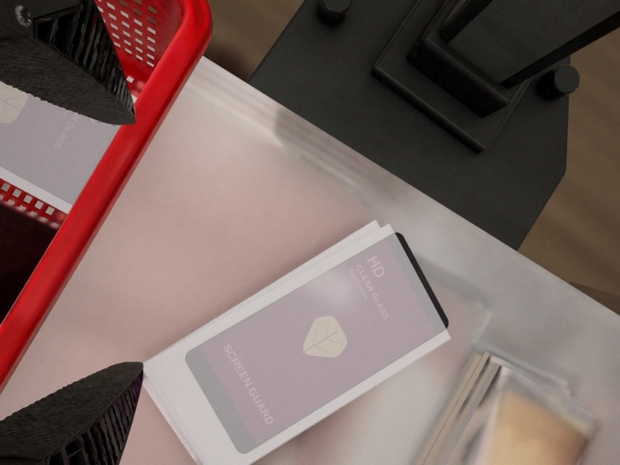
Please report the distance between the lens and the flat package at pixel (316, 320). 11.4 inches
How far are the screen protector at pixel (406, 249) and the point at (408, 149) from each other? 21.6 inches
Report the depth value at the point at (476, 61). 27.6 inches
